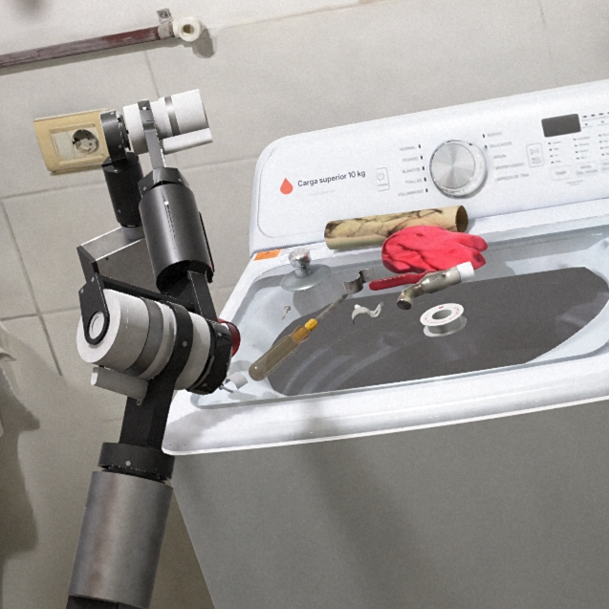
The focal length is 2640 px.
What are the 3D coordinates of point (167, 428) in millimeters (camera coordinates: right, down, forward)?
(-164, 149, 3166)

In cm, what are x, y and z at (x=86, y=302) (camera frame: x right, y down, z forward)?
(-22.3, -0.2, 269.5)

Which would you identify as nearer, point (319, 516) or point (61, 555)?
point (319, 516)

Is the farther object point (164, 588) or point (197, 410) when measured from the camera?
point (164, 588)

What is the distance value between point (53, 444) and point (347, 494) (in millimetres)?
1165

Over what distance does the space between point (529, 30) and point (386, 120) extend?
0.873 ft

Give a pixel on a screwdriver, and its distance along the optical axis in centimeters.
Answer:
(281, 355), 322.2 centimeters

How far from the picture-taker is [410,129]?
3.494m

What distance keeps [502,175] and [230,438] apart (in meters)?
0.579

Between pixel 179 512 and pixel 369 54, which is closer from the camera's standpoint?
pixel 369 54

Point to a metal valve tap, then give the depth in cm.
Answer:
[435,280], 327.1 cm

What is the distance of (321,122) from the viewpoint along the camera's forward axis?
3789mm

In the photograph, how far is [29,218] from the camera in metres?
4.002

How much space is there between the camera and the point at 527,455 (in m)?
3.019

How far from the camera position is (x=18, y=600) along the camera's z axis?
4.336 metres

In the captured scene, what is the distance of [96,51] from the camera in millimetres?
3825

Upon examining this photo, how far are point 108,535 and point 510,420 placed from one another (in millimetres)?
570

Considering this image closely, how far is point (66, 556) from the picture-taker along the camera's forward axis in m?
4.268

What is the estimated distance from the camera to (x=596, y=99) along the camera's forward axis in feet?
11.177
